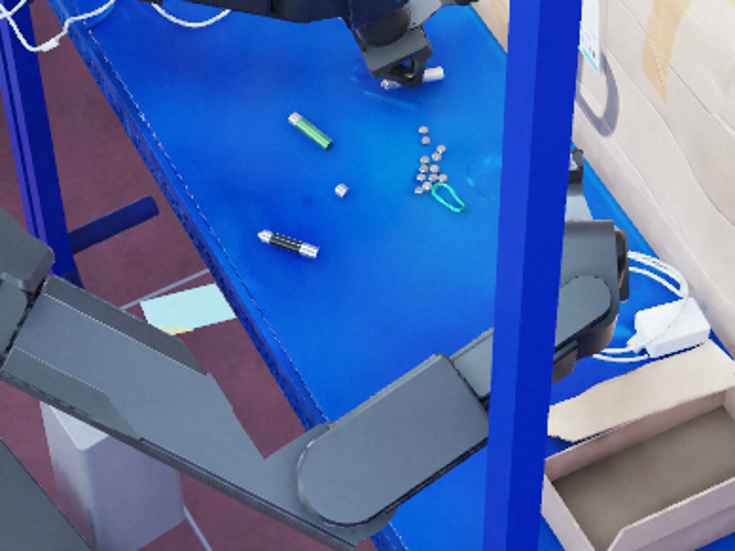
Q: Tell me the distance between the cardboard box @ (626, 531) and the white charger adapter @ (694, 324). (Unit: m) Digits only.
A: 0.31
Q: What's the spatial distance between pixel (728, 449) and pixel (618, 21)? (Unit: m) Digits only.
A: 0.42
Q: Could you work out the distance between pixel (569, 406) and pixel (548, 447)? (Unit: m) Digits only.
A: 0.06
